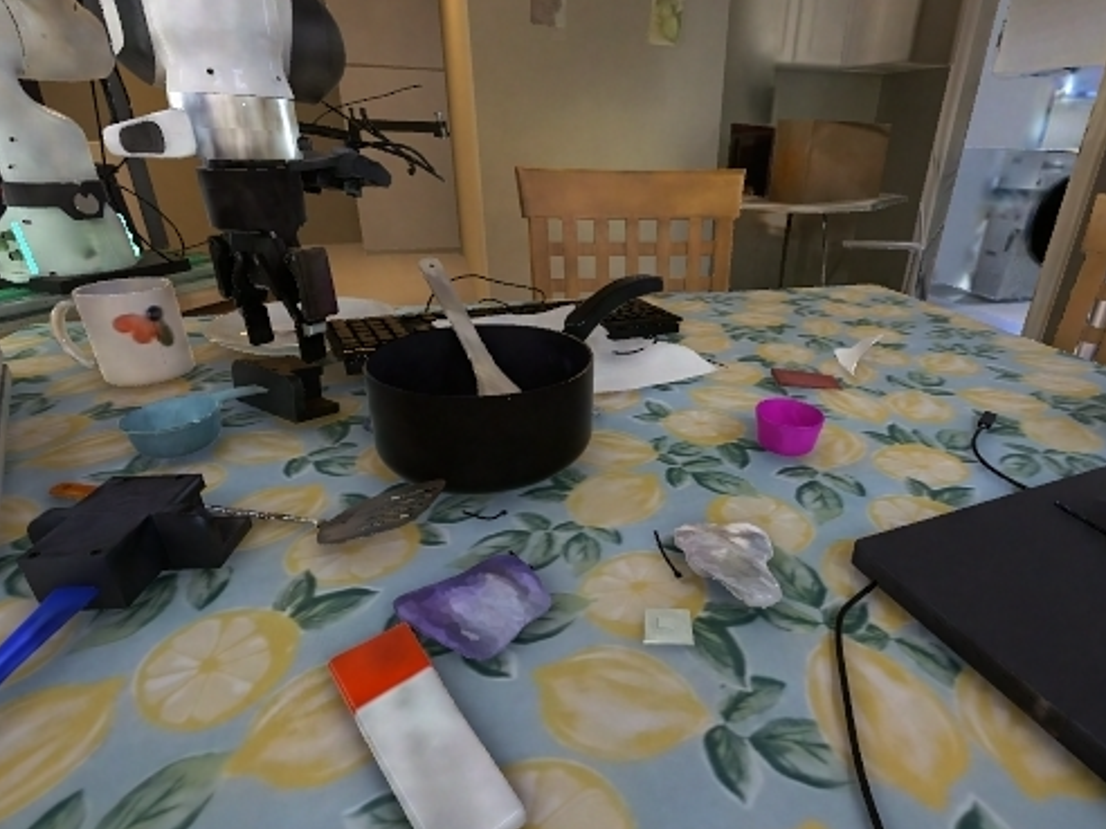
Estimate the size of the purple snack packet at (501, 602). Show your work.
Physical span ~ 6.9 cm
Opposite edges: (425, 635), (543, 585)
Apparent span = sqrt((543 - 425)**2 + (635 - 585)**2) = 128 px
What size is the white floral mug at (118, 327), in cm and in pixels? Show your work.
Physical span ~ 12.3 cm
Opposite edges: (106, 280), (133, 386)
Apparent span = sqrt((133 - 106)**2 + (386 - 280)**2) = 109 px
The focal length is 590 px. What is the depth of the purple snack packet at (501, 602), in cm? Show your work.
Depth = focal length * physical span / apparent span = 590 * 6.9 / 128 = 31.8 cm
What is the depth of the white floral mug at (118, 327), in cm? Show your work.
Depth = focal length * physical span / apparent span = 590 * 12.3 / 109 = 66.6 cm
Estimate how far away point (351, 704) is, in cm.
27.3
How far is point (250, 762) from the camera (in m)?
0.26
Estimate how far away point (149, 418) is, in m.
0.51
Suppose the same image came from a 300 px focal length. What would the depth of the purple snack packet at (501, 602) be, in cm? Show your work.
Depth = focal length * physical span / apparent span = 300 * 6.9 / 128 = 16.2 cm
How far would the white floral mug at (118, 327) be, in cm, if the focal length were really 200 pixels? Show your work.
Depth = focal length * physical span / apparent span = 200 * 12.3 / 109 = 22.6 cm
